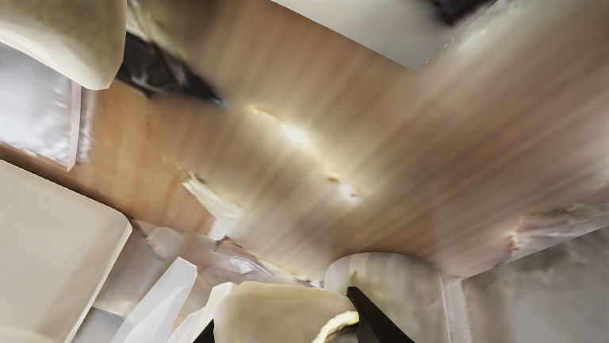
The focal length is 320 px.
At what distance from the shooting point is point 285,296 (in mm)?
93

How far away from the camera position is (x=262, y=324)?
0.237 feet

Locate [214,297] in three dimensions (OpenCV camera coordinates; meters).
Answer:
(-0.033, 0.046, 0.117)

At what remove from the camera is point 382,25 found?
8.1 cm

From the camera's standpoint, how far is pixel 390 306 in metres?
0.14

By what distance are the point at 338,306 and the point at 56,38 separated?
0.277 feet

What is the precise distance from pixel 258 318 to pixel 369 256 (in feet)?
0.33

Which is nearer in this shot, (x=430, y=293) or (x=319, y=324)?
(x=319, y=324)

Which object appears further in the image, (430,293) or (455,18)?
(430,293)

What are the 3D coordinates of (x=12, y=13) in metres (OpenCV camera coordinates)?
(-0.040, -0.022, 0.044)

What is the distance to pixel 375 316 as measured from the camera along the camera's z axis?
0.08 m

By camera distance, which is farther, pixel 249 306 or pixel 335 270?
pixel 335 270

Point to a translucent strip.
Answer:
(160, 299)

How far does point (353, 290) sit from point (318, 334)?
0.109 ft

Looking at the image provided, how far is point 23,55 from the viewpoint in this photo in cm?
10.3

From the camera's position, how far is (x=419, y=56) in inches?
3.36

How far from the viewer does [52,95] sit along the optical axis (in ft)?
0.37

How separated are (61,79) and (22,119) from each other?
0.04 meters
